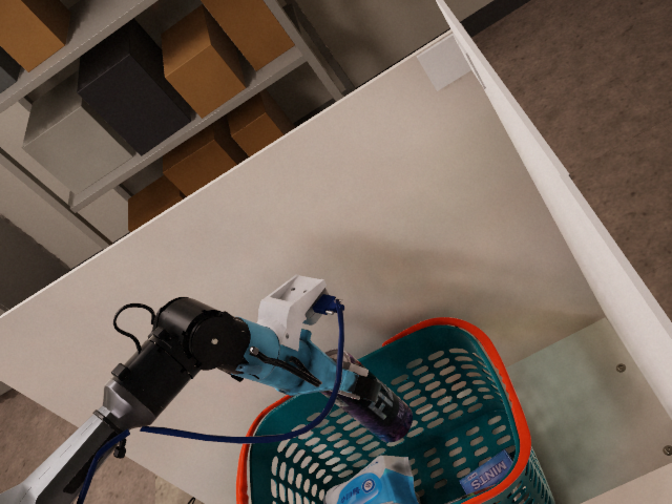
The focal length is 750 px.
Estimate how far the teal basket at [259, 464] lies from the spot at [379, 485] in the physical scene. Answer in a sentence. My estimate is 171mm.
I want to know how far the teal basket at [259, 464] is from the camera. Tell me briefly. Depth: 1054mm.
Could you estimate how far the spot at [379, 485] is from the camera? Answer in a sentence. It's 1011mm away.
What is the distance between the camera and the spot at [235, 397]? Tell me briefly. Depth: 1082mm.
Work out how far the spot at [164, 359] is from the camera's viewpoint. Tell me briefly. Estimated at 694mm.
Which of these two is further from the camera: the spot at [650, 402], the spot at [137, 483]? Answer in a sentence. I think the spot at [137, 483].
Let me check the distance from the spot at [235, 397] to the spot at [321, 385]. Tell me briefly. Around 321mm.
